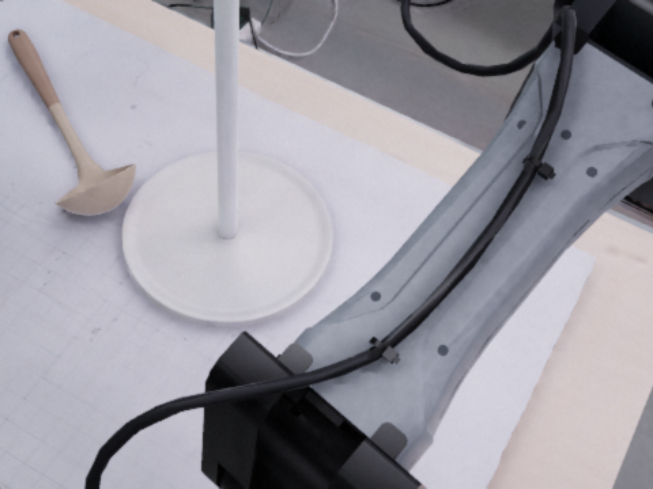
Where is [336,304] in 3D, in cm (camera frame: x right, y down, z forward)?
(1.0, 5.9, 93.6)

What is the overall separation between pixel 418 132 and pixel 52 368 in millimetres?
486

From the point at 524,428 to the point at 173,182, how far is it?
0.428m

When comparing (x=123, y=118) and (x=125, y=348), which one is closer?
(x=125, y=348)

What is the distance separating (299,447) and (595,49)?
8.21 inches

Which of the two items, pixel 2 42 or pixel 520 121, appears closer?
pixel 520 121

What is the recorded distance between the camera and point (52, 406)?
33.58 inches

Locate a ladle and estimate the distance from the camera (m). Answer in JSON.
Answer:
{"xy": [106, 192], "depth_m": 0.929}

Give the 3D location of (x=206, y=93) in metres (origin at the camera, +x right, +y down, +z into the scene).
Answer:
(-0.136, -0.171, 1.081)

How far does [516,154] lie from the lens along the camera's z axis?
1.247ft

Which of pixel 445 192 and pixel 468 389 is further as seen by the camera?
pixel 445 192

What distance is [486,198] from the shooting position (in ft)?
1.232

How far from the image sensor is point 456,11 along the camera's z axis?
2.145 metres

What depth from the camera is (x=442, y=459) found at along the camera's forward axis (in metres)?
0.854

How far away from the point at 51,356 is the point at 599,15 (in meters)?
0.641

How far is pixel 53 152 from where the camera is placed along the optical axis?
1.015 meters

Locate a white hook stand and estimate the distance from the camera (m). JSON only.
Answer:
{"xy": [203, 243], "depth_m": 0.949}

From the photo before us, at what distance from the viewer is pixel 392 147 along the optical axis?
1084 mm

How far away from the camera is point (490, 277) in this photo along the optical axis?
14.47 inches
